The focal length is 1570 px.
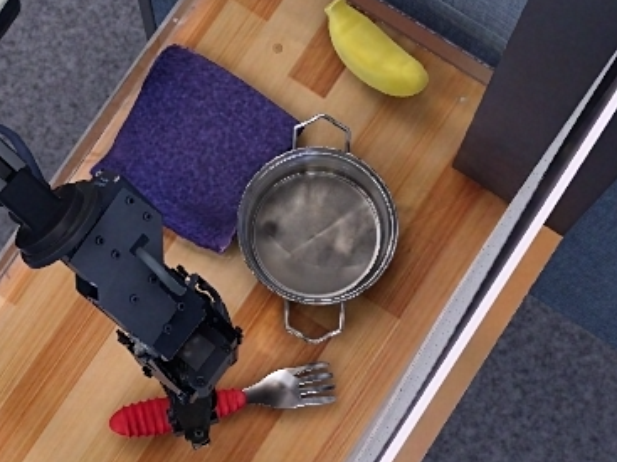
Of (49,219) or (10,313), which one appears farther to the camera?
(10,313)

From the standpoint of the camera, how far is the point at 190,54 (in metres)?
1.026

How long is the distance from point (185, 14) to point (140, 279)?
0.336m

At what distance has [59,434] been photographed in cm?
98.4

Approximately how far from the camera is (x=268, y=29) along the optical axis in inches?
41.06

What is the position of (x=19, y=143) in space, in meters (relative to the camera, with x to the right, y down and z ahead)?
(-0.143, -0.043, 0.770)

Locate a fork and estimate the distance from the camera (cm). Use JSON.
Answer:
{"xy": [288, 395], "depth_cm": 98.1}

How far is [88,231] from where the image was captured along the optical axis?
725 millimetres

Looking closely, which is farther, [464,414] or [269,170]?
[464,414]

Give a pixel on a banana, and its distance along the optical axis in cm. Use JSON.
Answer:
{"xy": [379, 47], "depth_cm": 100.8}

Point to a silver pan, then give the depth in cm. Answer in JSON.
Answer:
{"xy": [325, 200], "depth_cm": 101.8}

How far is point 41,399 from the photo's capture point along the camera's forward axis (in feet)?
3.244

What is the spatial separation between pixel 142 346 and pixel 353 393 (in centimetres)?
25.2

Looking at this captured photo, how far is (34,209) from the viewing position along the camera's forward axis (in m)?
0.727

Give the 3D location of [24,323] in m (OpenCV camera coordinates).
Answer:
(-0.182, 0.059, 0.998)

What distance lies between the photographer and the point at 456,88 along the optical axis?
1.038 m

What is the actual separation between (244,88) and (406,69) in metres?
0.109

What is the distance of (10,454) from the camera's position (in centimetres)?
98.1

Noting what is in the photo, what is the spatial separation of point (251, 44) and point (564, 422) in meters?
0.705

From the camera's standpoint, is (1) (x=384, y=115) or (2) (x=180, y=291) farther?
(1) (x=384, y=115)
